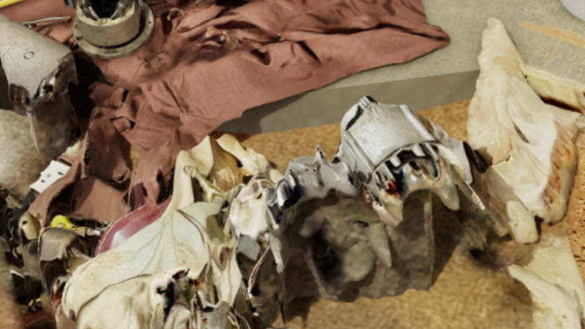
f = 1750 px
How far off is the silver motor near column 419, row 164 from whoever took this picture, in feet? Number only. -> 6.7
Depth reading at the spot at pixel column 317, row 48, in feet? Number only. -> 7.7
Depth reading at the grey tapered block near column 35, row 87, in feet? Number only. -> 7.3
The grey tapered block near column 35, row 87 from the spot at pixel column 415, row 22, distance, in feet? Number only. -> 1.7
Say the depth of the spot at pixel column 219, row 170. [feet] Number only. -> 7.4
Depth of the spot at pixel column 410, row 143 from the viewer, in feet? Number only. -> 6.8
